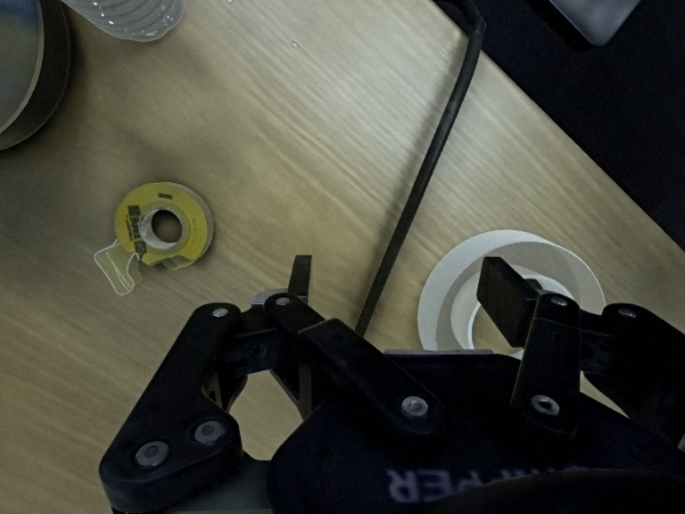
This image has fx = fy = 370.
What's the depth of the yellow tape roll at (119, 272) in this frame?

0.234 m.

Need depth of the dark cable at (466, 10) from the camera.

0.241 m.

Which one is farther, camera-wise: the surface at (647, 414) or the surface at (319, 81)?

The surface at (319, 81).

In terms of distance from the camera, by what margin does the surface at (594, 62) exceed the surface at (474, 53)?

0.787 m.

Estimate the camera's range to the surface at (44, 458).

0.272 m.

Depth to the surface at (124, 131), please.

0.232 m.

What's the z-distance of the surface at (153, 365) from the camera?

0.266 m.

